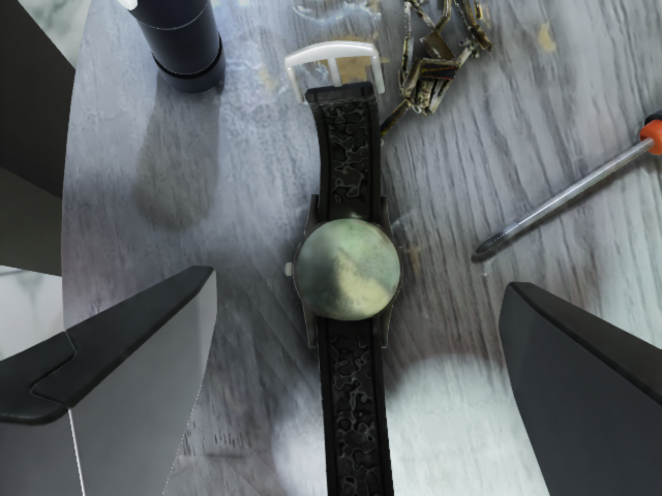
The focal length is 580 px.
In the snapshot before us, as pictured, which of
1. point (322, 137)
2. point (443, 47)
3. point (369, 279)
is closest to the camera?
point (322, 137)

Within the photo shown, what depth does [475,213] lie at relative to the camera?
9.67 inches

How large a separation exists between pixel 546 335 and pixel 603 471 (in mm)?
21

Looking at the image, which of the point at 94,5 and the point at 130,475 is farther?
the point at 94,5

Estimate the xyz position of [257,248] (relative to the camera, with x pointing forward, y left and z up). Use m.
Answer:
(0.237, 0.030, 0.000)

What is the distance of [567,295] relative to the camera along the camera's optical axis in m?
0.244

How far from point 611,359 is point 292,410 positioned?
0.171m

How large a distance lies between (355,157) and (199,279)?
12.5cm

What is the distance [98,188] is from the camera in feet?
0.770

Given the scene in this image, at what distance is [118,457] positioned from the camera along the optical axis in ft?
0.226

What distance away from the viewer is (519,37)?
0.257 metres

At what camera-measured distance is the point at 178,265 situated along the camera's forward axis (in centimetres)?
23.3

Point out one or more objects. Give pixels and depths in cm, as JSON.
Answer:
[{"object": "watch", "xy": [335, 284], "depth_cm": 22.3}]

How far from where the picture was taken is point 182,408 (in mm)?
90

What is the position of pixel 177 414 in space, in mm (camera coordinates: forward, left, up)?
(88, 23, -25)

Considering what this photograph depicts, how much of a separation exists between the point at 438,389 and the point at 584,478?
15.9cm

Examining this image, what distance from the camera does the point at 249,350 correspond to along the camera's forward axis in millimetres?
231

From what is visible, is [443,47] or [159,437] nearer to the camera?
[159,437]
